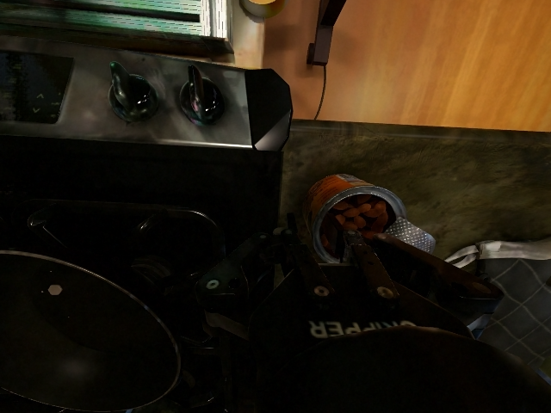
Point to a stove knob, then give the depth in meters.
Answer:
(204, 107), 0.175 meters

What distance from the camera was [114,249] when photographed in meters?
0.246

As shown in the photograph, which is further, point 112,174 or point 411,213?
point 411,213

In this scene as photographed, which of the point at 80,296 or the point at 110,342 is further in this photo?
the point at 110,342

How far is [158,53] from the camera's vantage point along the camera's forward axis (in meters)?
0.274

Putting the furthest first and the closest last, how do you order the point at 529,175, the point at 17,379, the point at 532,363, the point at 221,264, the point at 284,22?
the point at 284,22, the point at 532,363, the point at 529,175, the point at 17,379, the point at 221,264

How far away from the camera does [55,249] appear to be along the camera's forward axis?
131 mm

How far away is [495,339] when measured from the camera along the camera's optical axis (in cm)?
28.3

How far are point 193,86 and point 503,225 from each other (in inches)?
16.05

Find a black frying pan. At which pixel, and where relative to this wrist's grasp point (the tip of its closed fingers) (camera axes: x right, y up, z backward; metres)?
[120, 309], offset (-0.198, -0.095, -0.014)

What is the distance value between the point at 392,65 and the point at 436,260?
1.252 metres

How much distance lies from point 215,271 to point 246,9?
365mm

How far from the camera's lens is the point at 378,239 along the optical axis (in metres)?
0.116

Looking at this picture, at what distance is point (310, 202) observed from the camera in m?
0.186

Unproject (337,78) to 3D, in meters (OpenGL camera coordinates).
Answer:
(0.334, 0.694, -0.938)

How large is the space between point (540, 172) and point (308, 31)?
108.3 cm

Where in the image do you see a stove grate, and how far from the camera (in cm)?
[37,222], 15.8 cm

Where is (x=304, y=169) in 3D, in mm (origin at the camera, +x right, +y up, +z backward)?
(34, 43, -202)

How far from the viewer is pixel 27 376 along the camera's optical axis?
180 millimetres

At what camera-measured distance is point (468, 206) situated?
217 mm
